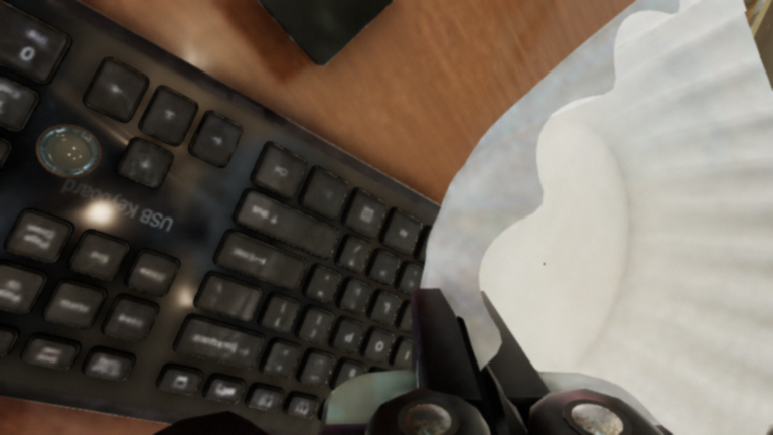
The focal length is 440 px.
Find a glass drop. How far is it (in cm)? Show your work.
Position in the image: (54, 143)
Endpoints: (68, 124), (68, 176)
Span in the image = 176 − 124 = 52 px
True span ≈ 1.8 cm
Distance = focal length × true span ÷ span in the image = 440 × 1.8 ÷ 52 = 15.2 cm
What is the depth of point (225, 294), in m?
0.186
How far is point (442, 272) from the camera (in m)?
0.078
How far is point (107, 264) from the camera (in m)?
0.164
